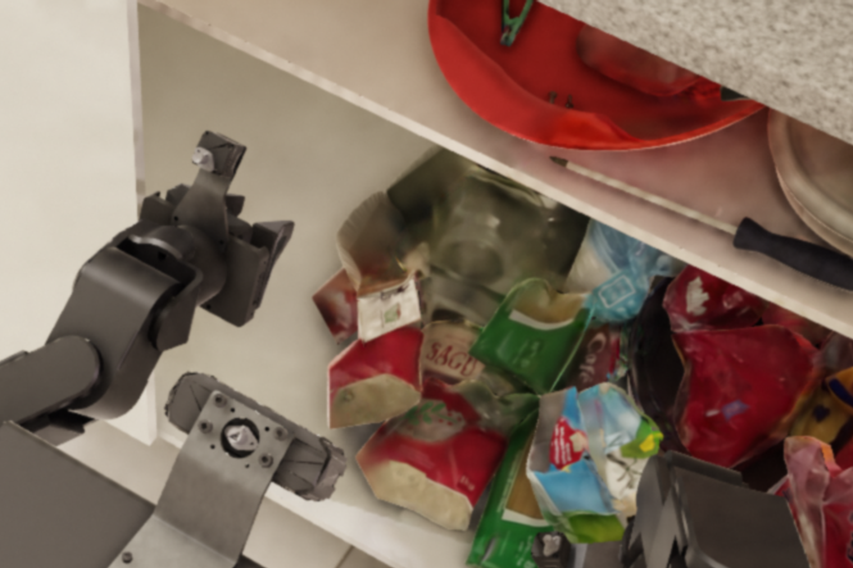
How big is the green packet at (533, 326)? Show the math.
Actual span ≈ 8.1 cm
Edge pixels: (500, 305), (574, 352)
Span in the image = √((574 − 500)² + (352 − 305)²) = 88 px
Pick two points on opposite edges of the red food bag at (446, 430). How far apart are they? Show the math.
Actual span ≈ 13.1 cm
Edge pixels: (402, 506), (477, 380)
Span in the image = √((477 − 402)² + (506 − 380)²) = 147 px
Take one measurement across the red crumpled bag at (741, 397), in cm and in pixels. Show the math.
Actual span ≈ 12.6 cm
Edge pixels: (674, 402), (810, 392)
Span in the image = √((810 − 674)² + (402 − 392)²) = 136 px
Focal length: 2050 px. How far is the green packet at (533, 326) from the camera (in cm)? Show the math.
Depth = focal length × actual span ÷ span in the image = 2050 × 8.1 ÷ 88 = 188.7 cm
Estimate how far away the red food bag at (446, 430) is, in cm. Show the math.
Depth = focal length × actual span ÷ span in the image = 2050 × 13.1 ÷ 147 = 182.7 cm
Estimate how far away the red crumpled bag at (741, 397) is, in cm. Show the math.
Depth = focal length × actual span ÷ span in the image = 2050 × 12.6 ÷ 136 = 189.9 cm
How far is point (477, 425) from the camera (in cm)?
184.3
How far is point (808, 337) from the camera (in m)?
1.947
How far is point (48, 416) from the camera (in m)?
1.388
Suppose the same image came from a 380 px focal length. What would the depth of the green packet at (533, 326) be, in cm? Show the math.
Depth = focal length × actual span ÷ span in the image = 380 × 8.1 ÷ 88 = 35.0 cm
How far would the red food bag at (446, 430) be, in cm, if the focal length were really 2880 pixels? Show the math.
Depth = focal length × actual span ÷ span in the image = 2880 × 13.1 ÷ 147 = 256.7 cm
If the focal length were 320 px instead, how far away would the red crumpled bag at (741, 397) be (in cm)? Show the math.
Depth = focal length × actual span ÷ span in the image = 320 × 12.6 ÷ 136 = 29.6 cm
